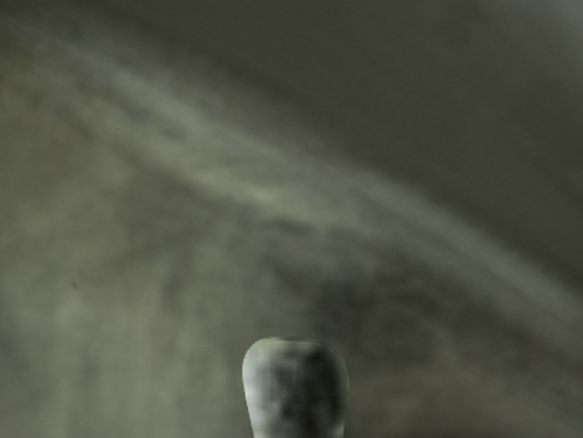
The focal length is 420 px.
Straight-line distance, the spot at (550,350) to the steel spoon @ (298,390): 10cm.
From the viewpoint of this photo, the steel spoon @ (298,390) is 6cm away.
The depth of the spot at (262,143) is 11cm.
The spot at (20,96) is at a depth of 13cm.
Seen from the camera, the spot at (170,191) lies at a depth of 12cm.
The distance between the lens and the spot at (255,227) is 12cm.
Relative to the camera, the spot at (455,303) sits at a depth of 11cm.
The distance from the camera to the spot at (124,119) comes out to 12cm.
